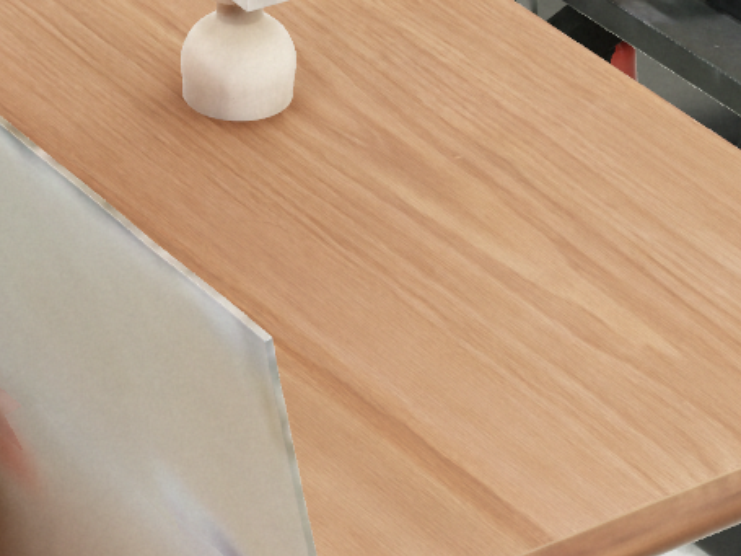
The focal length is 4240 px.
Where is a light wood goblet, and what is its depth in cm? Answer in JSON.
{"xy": [243, 82], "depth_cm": 175.5}
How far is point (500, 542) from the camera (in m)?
1.523
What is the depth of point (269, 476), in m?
1.388
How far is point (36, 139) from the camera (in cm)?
175.1
